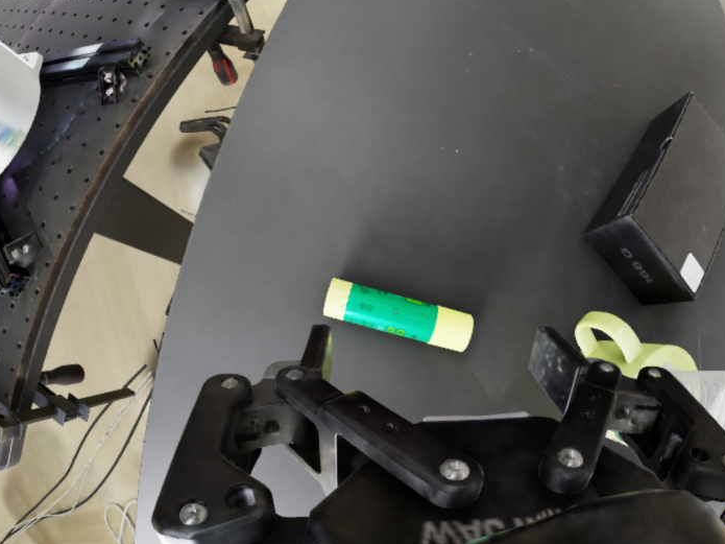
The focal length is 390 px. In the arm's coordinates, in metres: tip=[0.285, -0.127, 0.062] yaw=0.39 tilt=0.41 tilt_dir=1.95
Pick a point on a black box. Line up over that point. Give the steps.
Black box: at (673, 191)
Spot straight below the gripper: (400, 330)
Offset right in the picture ≈ 0.236 m
Offset up in the picture ≈ 0.115 m
Picture right, in the arm's axes = (cos(yaw), sin(yaw)) = (cos(0.39), sin(0.39)) = (0.925, 0.380)
Picture up, in the arm's axes = (-sin(yaw), cos(yaw)) = (-0.380, 0.925)
Move = offset right * picture right + offset up * picture up = 0.236 * (0.925, 0.380) + 0.115 * (-0.380, 0.925) = (0.175, 0.196) m
Target = tip + move = (0.285, -0.127) + (0.175, 0.196) = (0.460, 0.069) m
Distance to move = sqrt(0.175^2 + 0.196^2) = 0.263 m
Lined up before moving (within 0.02 m)? 0.263 >= 0.02, so no
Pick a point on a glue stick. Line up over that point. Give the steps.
Glue stick: at (342, 306)
Spot straight below the gripper: (400, 330)
Offset right in the picture ≈ -0.044 m
Offset up in the picture ≈ 0.017 m
Picture right, in the arm's axes = (cos(yaw), sin(yaw)) = (cos(0.39), sin(0.39)) = (0.925, 0.380)
Picture up, in the arm's axes = (-sin(yaw), cos(yaw)) = (-0.380, 0.925)
Move = offset right * picture right + offset up * picture up = -0.044 * (0.925, 0.380) + 0.017 * (-0.380, 0.925) = (-0.047, -0.001) m
Target = tip + move = (0.285, -0.127) + (-0.047, -0.001) = (0.238, -0.128) m
Distance to move = sqrt((-0.047)^2 + (-0.001)^2) = 0.047 m
Lined up before moving (within 0.02 m)? 0.047 >= 0.02, so no
